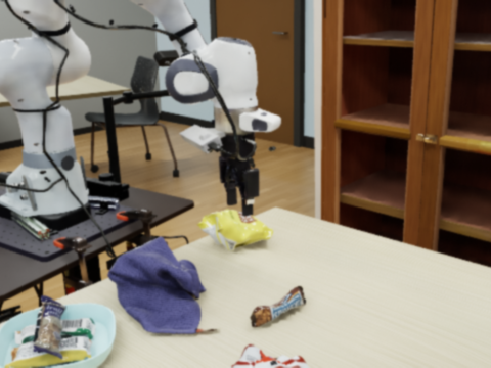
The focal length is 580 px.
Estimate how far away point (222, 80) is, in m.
1.112
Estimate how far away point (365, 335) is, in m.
0.972
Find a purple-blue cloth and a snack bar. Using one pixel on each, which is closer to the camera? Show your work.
Purple-blue cloth: at (146, 296), depth ≈ 104.7 cm
Snack bar: at (47, 319), depth ≈ 92.0 cm
Comparison: 92.0 < 104.7
Closer: snack bar
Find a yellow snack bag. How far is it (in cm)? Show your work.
Position in the image: (221, 232)
Opposite edges: (206, 215), (257, 241)
Apparent size = √((257 − 206)² + (241 − 215)²) = 57 px
Actual size ≈ 12.8 cm
Distance from the camera = focal length × actual size / apparent size = 580 × 12.8 / 57 = 130.2 cm
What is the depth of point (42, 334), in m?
0.880
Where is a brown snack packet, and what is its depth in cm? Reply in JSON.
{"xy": [286, 303], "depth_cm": 102.8}
